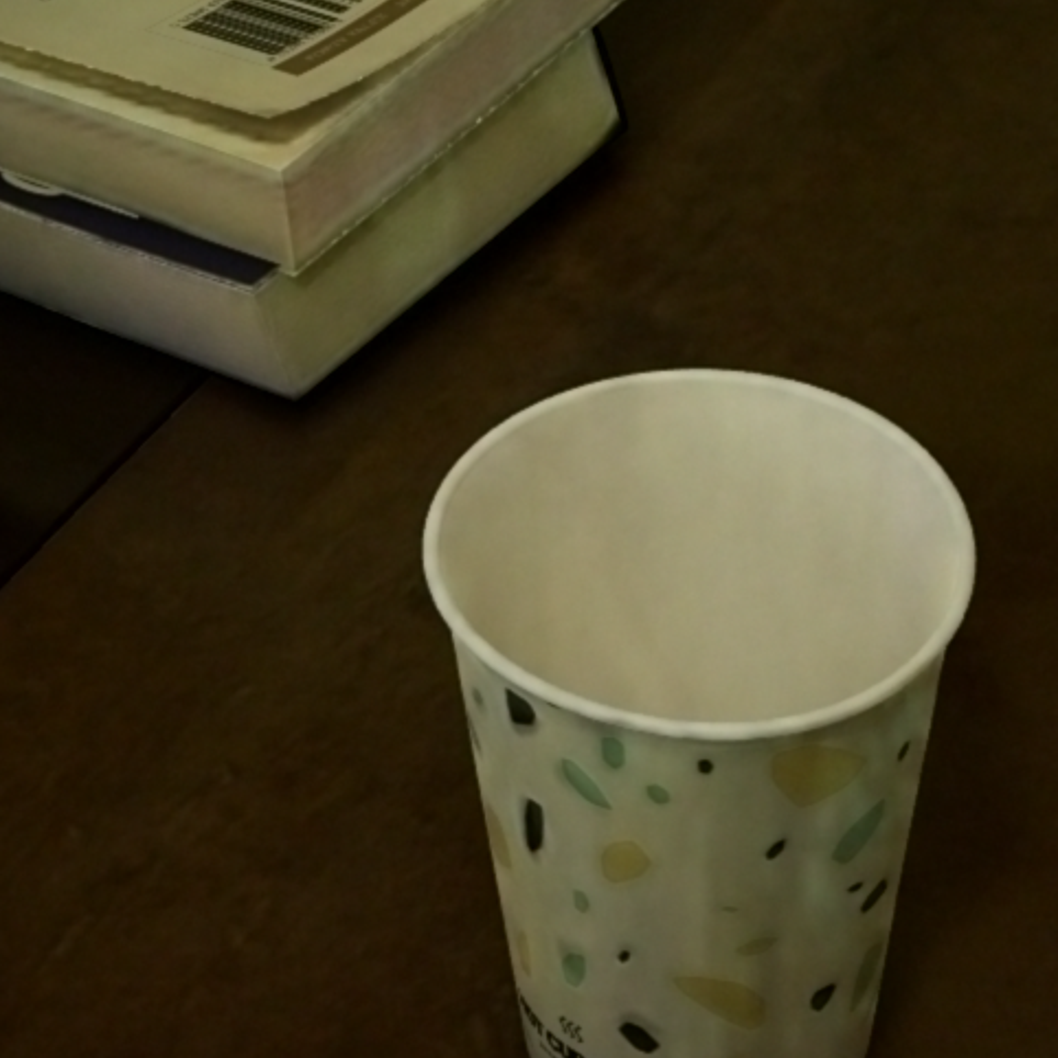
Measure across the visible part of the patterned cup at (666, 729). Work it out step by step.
Actual span ~ 7.4 cm
Edges: (469, 729), (928, 729)
Span in the image = 928 - 469 = 459 px
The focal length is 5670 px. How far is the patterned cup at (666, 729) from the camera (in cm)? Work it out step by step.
Distance from the camera = focal length * actual span / span in the image = 5670 * 7.4 / 459 = 91.4 cm
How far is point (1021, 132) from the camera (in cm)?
117.8
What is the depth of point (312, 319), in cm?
109.9
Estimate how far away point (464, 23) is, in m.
1.11
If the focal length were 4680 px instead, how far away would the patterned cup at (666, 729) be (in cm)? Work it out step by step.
Distance from the camera = focal length * actual span / span in the image = 4680 * 7.4 / 459 = 75.5 cm
